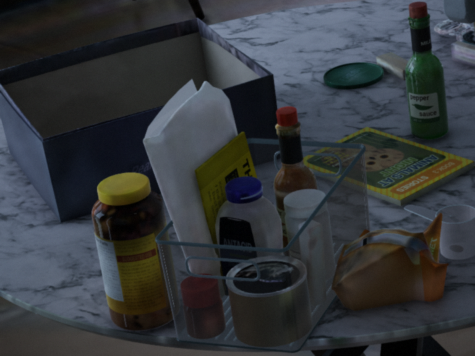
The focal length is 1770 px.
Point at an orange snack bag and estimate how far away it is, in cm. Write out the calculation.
Position in the image: (406, 259)
Endpoints: (335, 270), (439, 256)
Apparent span = √((439 − 335)² + (270 − 256)²) = 105 px
Physical span ≈ 11.5 cm
Distance from the camera = focal length × physical span / apparent span = 1770 × 11.5 / 105 = 193.9 cm
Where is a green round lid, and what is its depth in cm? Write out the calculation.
Position in the image: (345, 80)
Endpoints: (323, 79), (383, 72)
Apparent span = √((383 − 323)² + (79 − 72)²) = 60 px
Physical span ≈ 8.5 cm
Distance from the camera = focal length × physical span / apparent span = 1770 × 8.5 / 60 = 250.8 cm
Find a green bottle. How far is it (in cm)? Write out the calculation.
Position in the image: (432, 116)
Endpoints: (418, 18), (431, 139)
Apparent span = √((431 − 418)² + (139 − 18)²) = 122 px
Physical span ≈ 16.0 cm
Distance from the camera = focal length × physical span / apparent span = 1770 × 16.0 / 122 = 232.1 cm
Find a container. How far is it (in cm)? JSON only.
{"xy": [266, 305], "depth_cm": 181.2}
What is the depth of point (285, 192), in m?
1.97
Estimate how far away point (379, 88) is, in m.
2.44
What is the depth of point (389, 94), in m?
2.42
